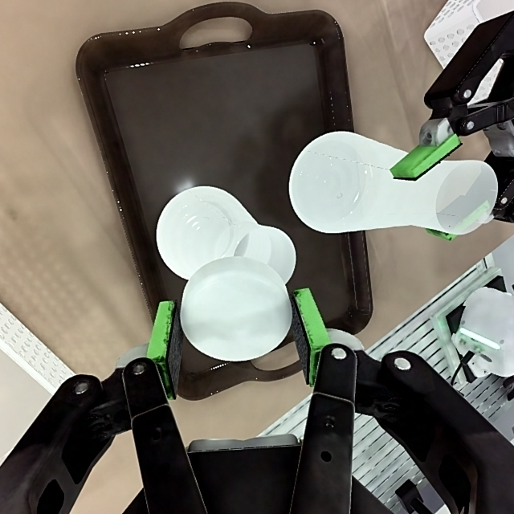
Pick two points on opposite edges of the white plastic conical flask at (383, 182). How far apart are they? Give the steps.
True span ~ 16.4 cm
Endpoints: (289, 181), (497, 184)
Span in pixels = sqrt((497 - 289)**2 + (184 - 181)**2) = 208 px
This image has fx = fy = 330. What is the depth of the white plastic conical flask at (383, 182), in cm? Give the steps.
Depth = focal length * true span / span in pixels = 330 * 16.4 / 208 = 26.0 cm
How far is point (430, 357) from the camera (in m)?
0.77
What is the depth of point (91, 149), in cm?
33.1
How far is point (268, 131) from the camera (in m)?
0.38
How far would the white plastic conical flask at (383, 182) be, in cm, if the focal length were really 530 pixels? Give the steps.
Depth = focal length * true span / span in pixels = 530 * 16.4 / 208 = 41.8 cm
